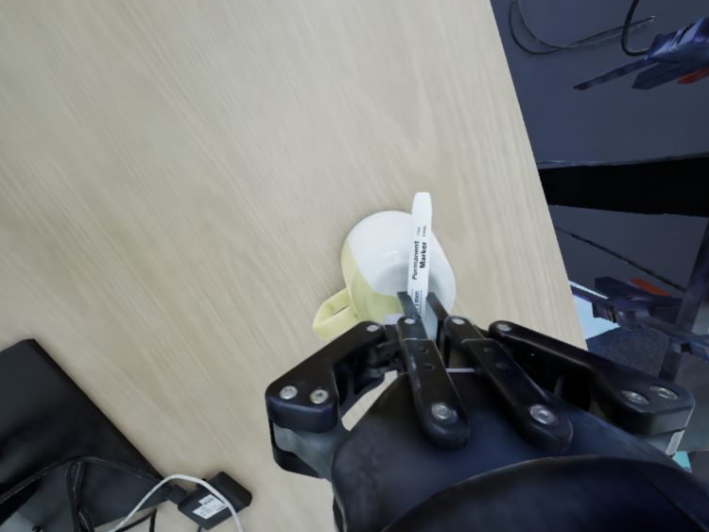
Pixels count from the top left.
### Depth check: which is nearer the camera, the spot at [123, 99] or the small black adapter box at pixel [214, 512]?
the spot at [123, 99]

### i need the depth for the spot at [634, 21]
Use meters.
0.833 metres

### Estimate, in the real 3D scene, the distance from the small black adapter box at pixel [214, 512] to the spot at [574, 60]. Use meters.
1.432 metres

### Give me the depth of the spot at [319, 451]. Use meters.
0.074 metres

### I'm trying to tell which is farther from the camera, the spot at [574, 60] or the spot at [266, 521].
the spot at [574, 60]

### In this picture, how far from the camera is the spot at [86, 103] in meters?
0.244 metres

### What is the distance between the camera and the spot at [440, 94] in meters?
0.237 metres

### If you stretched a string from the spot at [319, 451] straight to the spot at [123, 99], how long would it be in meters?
0.330 metres

